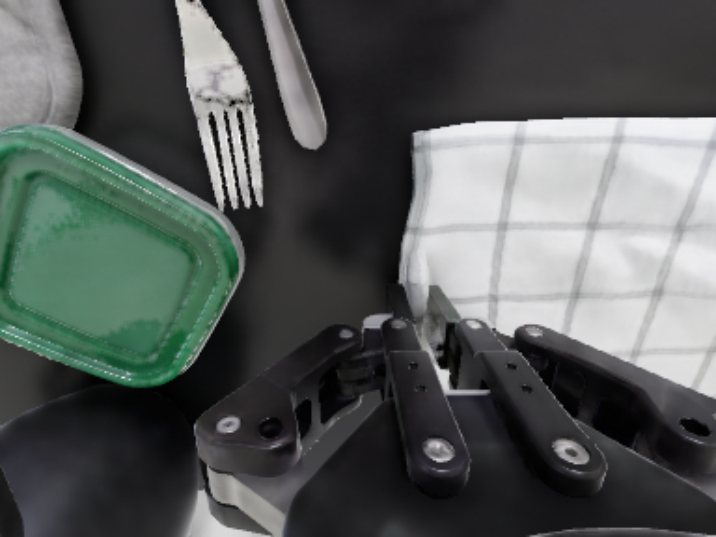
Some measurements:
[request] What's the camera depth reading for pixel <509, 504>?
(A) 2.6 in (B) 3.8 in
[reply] (A)
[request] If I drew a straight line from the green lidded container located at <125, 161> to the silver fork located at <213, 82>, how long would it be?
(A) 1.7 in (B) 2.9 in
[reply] (A)
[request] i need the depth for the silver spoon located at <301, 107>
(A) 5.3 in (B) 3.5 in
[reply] (A)
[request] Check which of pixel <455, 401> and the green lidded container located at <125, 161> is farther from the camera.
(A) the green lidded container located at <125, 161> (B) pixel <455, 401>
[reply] (A)
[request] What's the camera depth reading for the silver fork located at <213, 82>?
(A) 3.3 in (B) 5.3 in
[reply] (B)
